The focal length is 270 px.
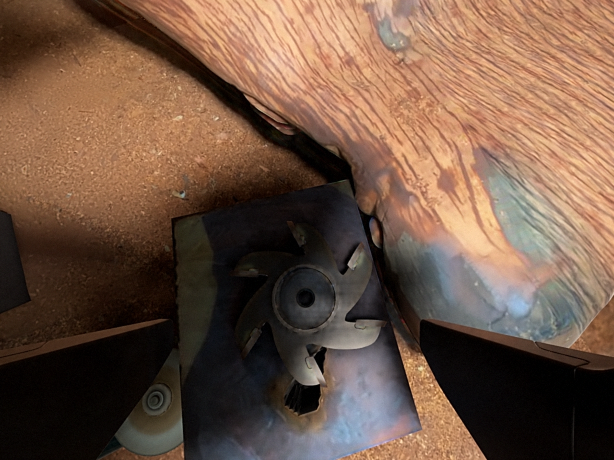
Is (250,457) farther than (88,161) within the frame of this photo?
No

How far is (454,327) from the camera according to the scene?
0.078 meters

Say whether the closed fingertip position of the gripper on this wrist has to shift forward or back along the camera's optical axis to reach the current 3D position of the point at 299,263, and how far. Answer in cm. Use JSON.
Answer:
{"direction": "forward", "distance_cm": 4.2}

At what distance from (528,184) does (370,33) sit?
0.214m

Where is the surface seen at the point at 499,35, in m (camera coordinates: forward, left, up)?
(0.293, -0.207, 0.209)

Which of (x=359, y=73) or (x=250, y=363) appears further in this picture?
(x=359, y=73)

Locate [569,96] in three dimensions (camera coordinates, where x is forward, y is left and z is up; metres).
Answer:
(0.255, -0.246, 0.126)

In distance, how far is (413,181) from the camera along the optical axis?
0.231m

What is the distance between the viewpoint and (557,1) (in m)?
0.293

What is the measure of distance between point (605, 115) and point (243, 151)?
0.400 m

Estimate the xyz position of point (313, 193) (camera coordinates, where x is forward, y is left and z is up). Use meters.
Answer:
(0.158, -0.004, 0.021)

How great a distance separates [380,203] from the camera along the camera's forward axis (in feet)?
0.787

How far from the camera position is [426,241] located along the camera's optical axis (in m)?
0.216

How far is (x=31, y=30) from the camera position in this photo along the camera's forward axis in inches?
18.97

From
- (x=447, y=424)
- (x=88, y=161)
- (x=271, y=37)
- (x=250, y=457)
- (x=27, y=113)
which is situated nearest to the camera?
(x=250, y=457)

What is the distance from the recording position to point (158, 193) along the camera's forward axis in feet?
1.317

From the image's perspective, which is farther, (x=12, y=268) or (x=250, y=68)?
(x=12, y=268)

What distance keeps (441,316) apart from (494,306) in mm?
37

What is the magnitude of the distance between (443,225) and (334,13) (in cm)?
23.8

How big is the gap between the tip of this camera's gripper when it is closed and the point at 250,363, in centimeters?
5.4

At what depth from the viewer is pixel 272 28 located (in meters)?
0.261

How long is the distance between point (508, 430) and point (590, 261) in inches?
8.35

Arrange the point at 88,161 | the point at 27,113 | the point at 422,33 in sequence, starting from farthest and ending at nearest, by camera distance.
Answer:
the point at 27,113
the point at 88,161
the point at 422,33

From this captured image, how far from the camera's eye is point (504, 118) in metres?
0.245

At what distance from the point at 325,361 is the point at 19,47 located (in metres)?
0.728

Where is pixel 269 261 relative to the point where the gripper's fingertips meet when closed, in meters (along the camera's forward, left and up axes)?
(0.042, 0.015, 0.021)

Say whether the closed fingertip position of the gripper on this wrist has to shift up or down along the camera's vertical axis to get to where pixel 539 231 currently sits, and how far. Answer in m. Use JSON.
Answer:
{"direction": "up", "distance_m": 0.036}
